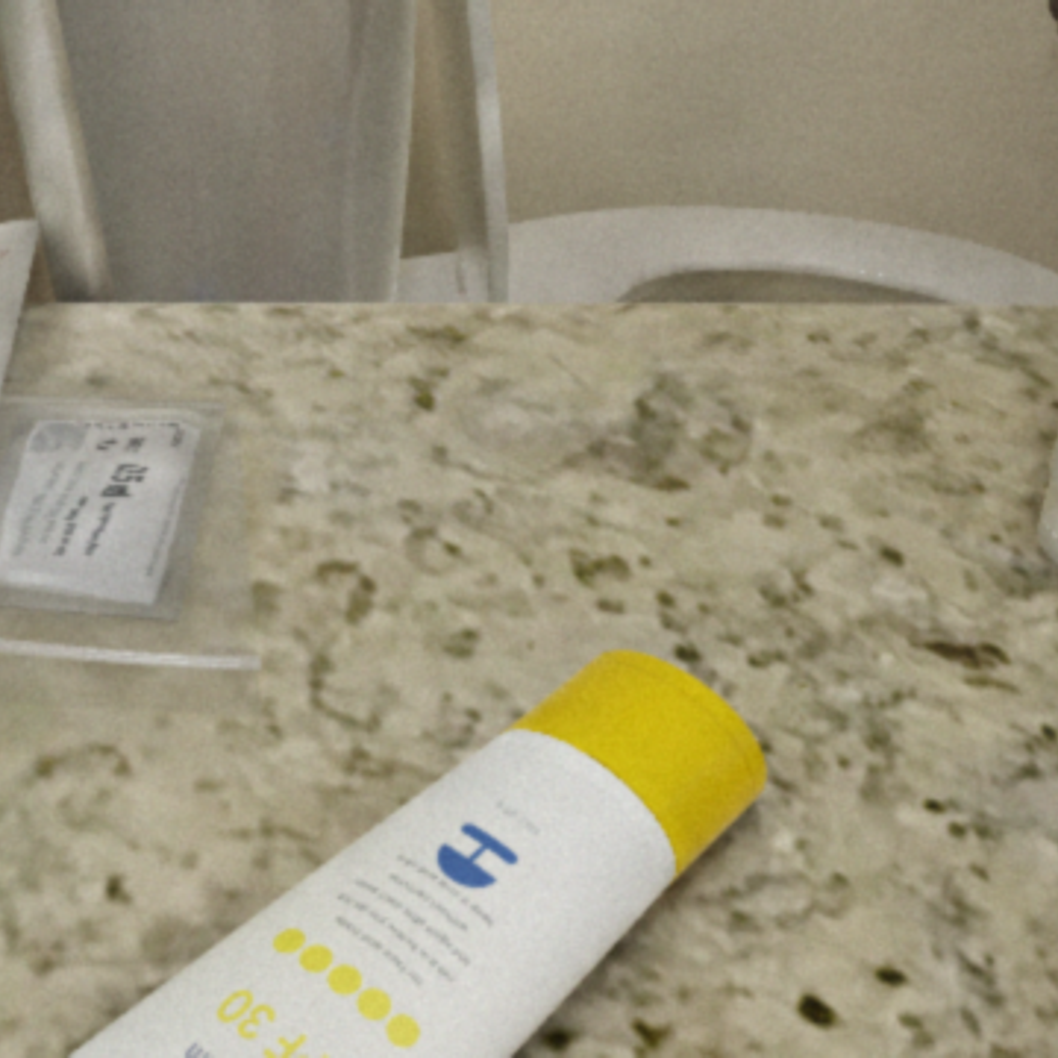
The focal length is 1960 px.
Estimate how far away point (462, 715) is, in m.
0.405
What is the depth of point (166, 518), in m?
0.449
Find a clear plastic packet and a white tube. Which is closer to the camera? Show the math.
Clear plastic packet: pixel (136, 480), depth ≈ 46.0 cm
White tube: pixel (483, 859), depth ≈ 33.7 cm
Depths: 33.7 < 46.0
Closer to the camera: white tube
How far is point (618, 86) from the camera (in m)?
1.717
